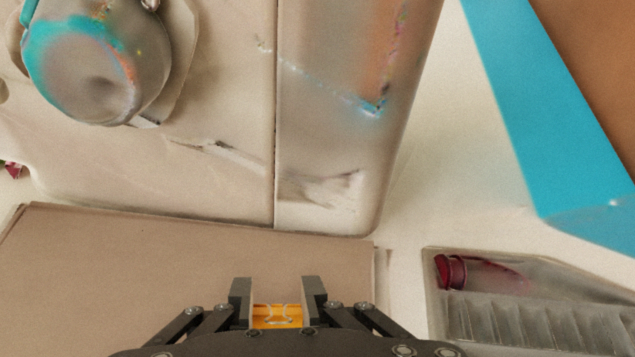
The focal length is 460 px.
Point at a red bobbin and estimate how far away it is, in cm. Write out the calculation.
Location: (453, 273)
Opposite edges: (448, 257), (460, 290)
Span in pixels = √((460 - 448)² + (290 - 257)²) = 35 px
True span ≈ 1.8 cm
Distance from the camera = focal length · true span / span in pixels = 460 · 1.8 / 35 = 23.7 cm
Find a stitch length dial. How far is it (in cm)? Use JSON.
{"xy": [79, 39], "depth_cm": 13.7}
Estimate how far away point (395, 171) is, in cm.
28.0
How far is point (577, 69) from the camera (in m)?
0.351
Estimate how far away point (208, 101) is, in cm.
18.4
